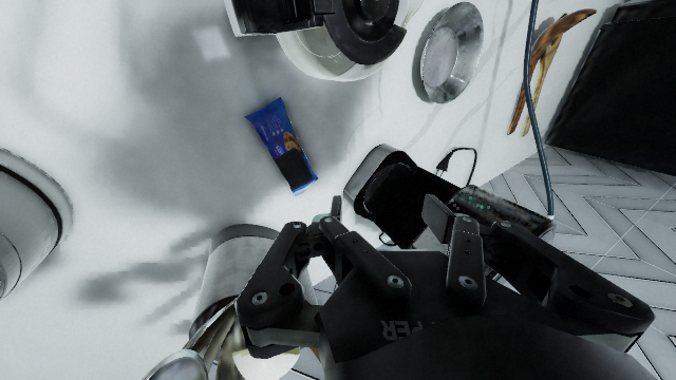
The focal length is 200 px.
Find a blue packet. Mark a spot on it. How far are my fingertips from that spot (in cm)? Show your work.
Where the fingertips would meet: pixel (381, 202), depth: about 17.0 cm
Blue packet: pixel (267, 119), depth: about 24.7 cm
Ahead = object depth - fingertip depth = 24.7 - 17.0 = 7.7 cm
Right of the fingertips: about -12.5 cm
Down from the fingertips: about -9.9 cm
Total distance = sqrt(ahead^2 + right^2 + down^2) = sqrt(7.7^2 + (-12.5)^2 + (-9.9)^2) = 17.7 cm
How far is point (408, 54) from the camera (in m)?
0.31
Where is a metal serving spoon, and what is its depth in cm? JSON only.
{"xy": [179, 362], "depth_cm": 12.9}
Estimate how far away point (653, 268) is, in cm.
40.0
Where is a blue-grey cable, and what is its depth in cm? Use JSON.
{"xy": [526, 65], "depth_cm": 35.2}
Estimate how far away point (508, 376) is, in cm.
3.1
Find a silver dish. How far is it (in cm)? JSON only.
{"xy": [465, 33], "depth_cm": 32.5}
